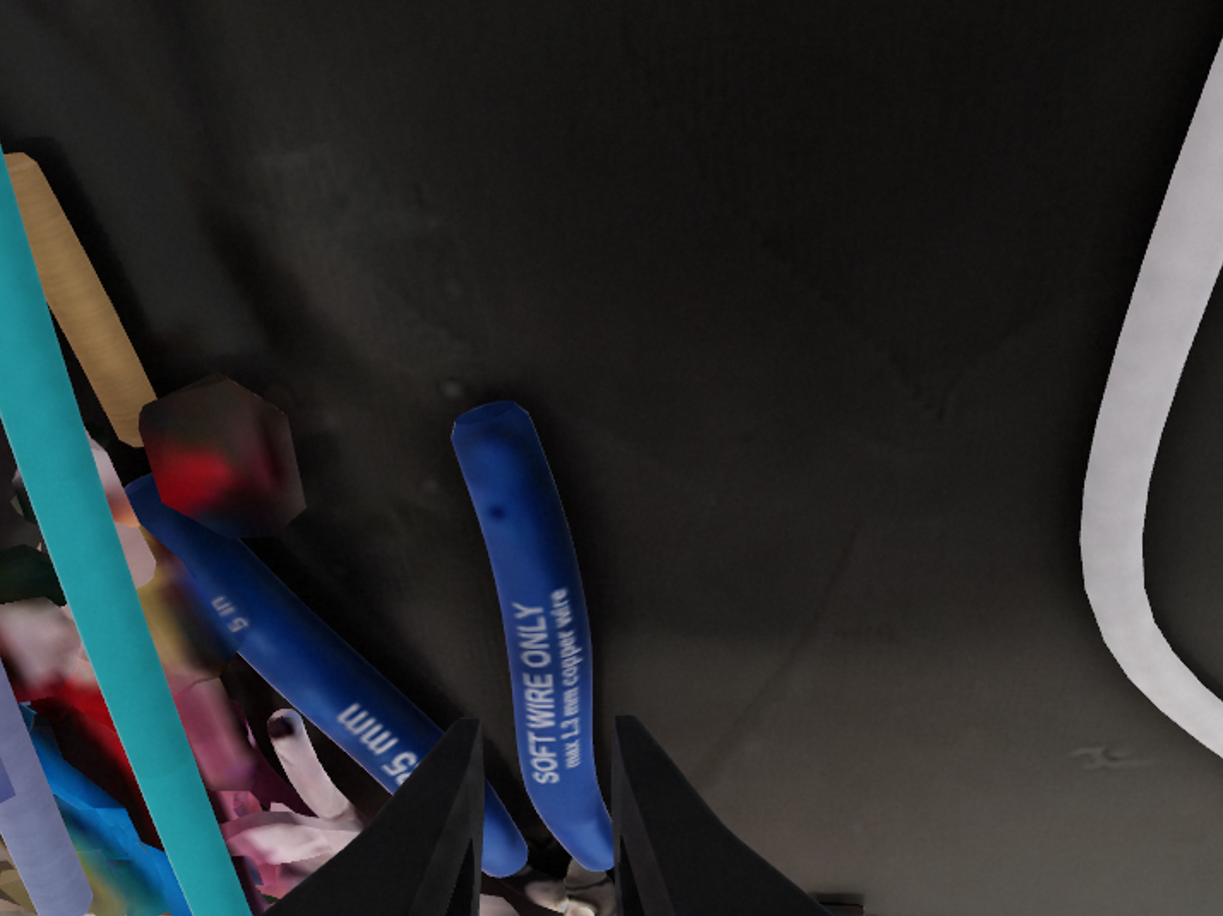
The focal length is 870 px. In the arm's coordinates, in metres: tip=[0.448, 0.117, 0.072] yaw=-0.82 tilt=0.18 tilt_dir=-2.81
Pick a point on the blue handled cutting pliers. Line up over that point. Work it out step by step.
Blue handled cutting pliers: pixel (550, 600)
Going straight down, the gripper lands at: (556, 669)
Gap right in the picture ≈ 0.000 m
Gap up in the picture ≈ 0.013 m
Picture right, in the arm's axes = (cos(yaw), sin(yaw)) = (cos(-0.82), sin(-0.82)) = (0.682, -0.731)
Picture up, in the arm's axes = (-sin(yaw), cos(yaw)) = (0.731, 0.682)
Move = gap right × picture right + gap up × picture up = 0.000 × (0.682, -0.731) + 0.013 × (0.731, 0.682) = (0.010, 0.009) m
Goal = tip + move = (0.448, 0.117) + (0.010, 0.009) = (0.458, 0.126) m
Length of the move = √(0.010² + 0.009²) = 0.013 m
Lined up before the move (within 0.02 m)? 0.013 < 0.02, so yes
